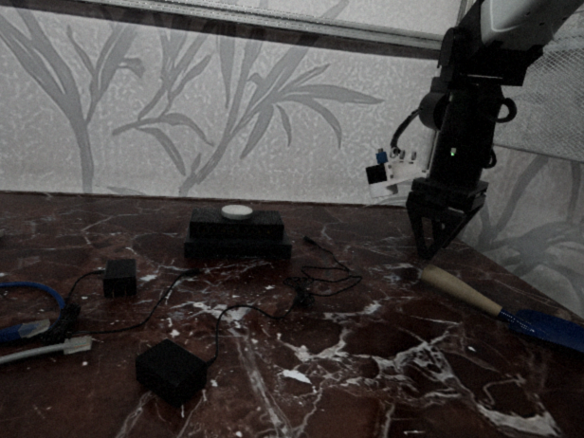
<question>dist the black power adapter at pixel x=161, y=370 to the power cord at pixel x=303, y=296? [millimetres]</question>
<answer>194 millimeters</answer>
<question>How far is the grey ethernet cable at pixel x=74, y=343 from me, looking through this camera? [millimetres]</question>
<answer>325 millimeters</answer>
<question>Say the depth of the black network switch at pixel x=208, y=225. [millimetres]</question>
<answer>537 millimeters</answer>
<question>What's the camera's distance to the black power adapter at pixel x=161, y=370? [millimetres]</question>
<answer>290 millimeters</answer>
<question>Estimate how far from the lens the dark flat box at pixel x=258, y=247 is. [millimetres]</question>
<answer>547 millimeters</answer>
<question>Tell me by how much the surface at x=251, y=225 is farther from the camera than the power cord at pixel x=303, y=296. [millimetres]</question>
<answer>106 millimeters</answer>
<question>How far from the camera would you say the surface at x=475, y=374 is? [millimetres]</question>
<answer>365 millimeters</answer>
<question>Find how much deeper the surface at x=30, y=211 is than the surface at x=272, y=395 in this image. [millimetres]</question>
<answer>329 millimeters</answer>
